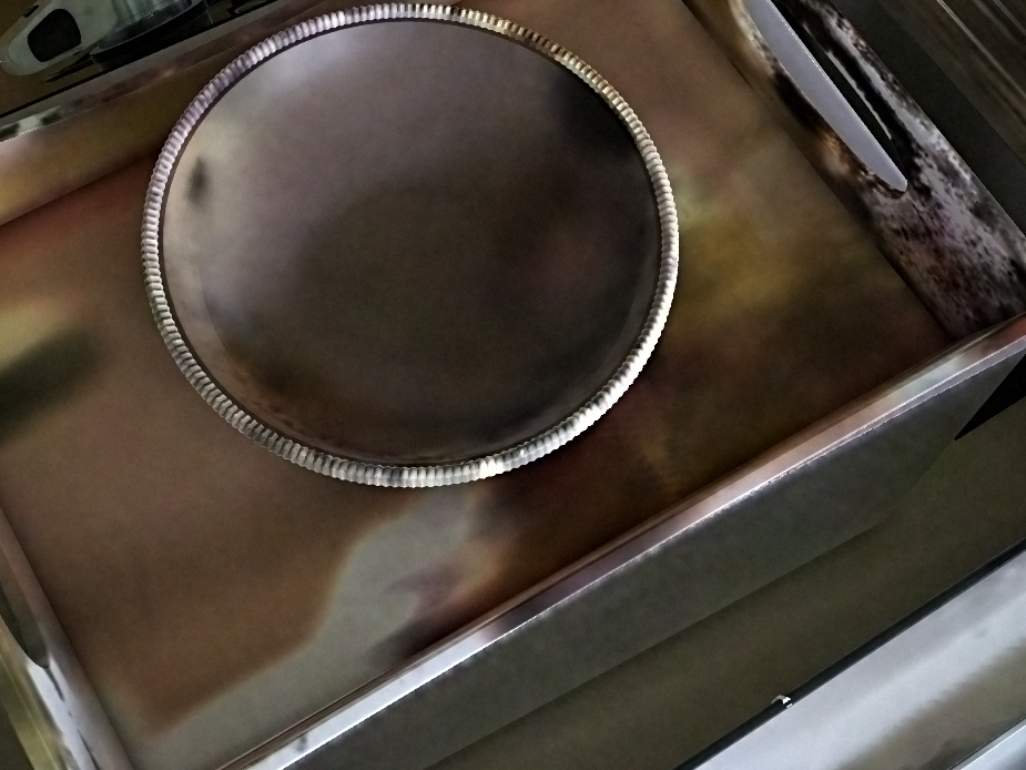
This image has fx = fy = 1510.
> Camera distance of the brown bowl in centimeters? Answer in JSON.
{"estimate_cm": 75.3}
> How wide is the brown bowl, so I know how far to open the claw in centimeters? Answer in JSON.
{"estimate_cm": 25.1}
